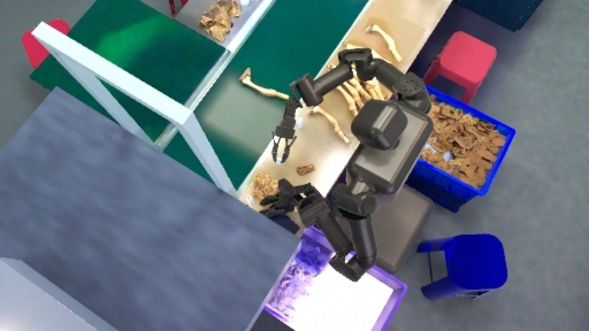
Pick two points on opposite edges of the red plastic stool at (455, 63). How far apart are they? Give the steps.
Physical span ≈ 27.9 cm
Opposite edges: (438, 54), (483, 79)
Span in the image = √((483 - 438)² + (79 - 54)²) = 51 px
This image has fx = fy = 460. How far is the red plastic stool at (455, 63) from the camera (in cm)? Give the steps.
Distance from the camera = focal length × physical span / span in the image = 460 × 27.9 / 51 = 251.6 cm
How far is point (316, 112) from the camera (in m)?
2.092
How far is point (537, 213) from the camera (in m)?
2.713
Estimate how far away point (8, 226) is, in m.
1.681
